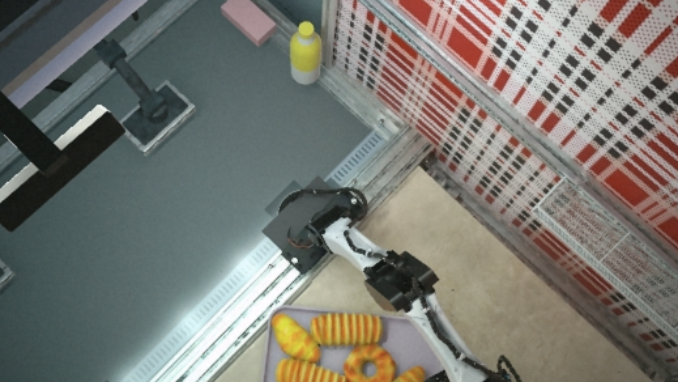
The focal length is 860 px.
Is the gap between the camera and the pink box near [251, 20] smaller than 3 meters?
Answer:
yes
Let me know whether the yellow bread near [290, 329] is farther from the camera than 0.9 meters.
Answer:
yes
Check whether the distance from the camera to point [331, 310] exceeds 4 meters.
Answer:
no
How far is the orange ring shaped bread near [379, 361] from where the picture was taken? Reply in plain English.
Answer:
Close to 1.77 meters.
Is point [531, 160] nearer to the camera than point [375, 83], or the other way round? Reply in plain English.
Answer:
Point [531, 160], it seems.
How far would I have to move to get from the yellow bread near [290, 329] to point [674, 347] in a straight line? Reply in plain English.
Answer:
approx 0.80 meters
